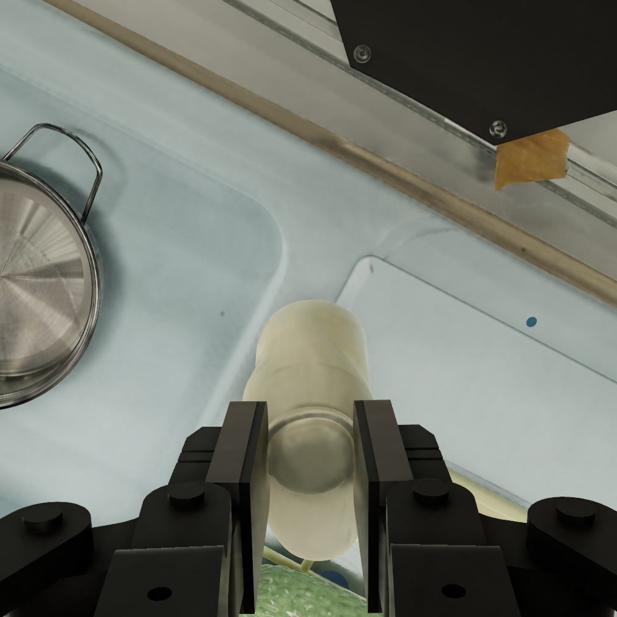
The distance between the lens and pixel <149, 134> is 28.3 centimeters.
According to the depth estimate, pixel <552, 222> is 38.3 centimeters from the camera.
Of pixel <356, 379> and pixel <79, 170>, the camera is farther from pixel <79, 170>.
